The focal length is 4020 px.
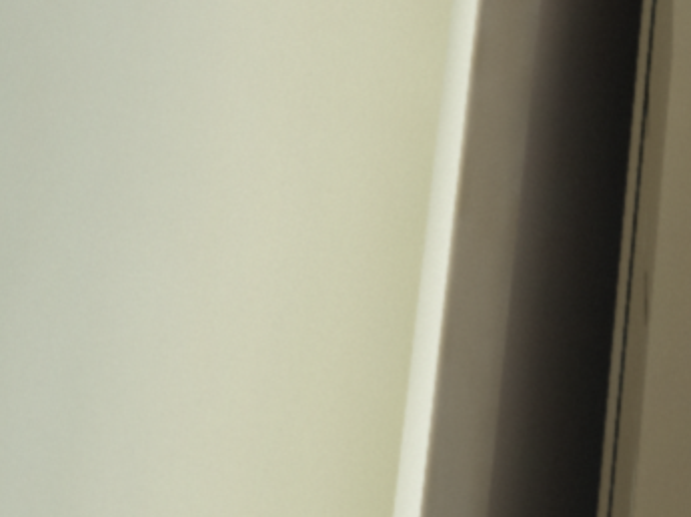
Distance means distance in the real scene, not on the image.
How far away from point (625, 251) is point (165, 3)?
97mm

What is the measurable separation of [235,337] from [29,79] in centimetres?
2.3

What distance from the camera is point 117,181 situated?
26.3 cm

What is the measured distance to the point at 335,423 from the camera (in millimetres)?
269

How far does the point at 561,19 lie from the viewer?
359 mm

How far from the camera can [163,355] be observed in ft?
0.857

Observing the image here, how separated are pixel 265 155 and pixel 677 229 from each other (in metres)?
0.219

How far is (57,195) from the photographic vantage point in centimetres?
25.8

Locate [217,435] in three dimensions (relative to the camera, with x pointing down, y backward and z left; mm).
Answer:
(12, -262, 8)

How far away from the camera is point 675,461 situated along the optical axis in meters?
0.472

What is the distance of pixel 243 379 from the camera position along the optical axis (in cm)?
26.5

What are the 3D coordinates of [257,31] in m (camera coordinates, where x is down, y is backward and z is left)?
(-0.016, -0.276, 0.006)

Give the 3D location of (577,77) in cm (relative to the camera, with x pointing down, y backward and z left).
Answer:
(-1.6, -35.6, -2.1)

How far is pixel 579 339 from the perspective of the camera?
0.343 metres

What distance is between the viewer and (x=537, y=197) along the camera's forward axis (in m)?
0.350

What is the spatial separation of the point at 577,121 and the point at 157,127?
0.093 m

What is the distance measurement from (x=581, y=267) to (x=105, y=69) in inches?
3.57
